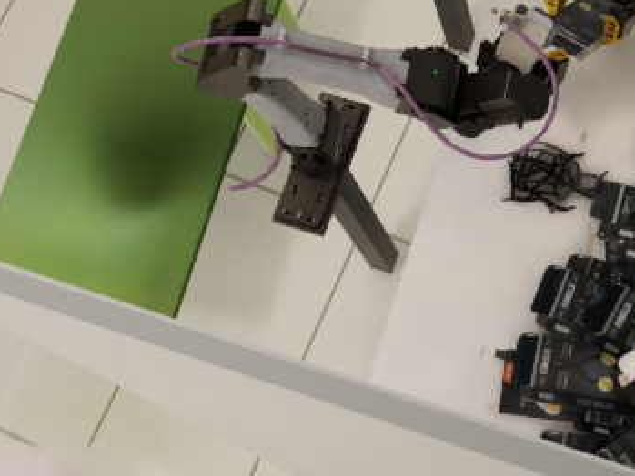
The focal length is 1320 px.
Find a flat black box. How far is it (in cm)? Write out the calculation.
Pixel: (555, 293)
Opposite edges: (560, 335), (583, 274)
Size in the image = √((583 - 560)² + (335 - 274)²) = 65 px
Physical size ≈ 8.7 cm
Distance = focal length × physical size / size in the image = 1320 × 8.7 / 65 = 176.7 cm
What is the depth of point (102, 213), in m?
2.154
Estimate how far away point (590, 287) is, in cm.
174.7
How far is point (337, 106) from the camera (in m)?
1.955
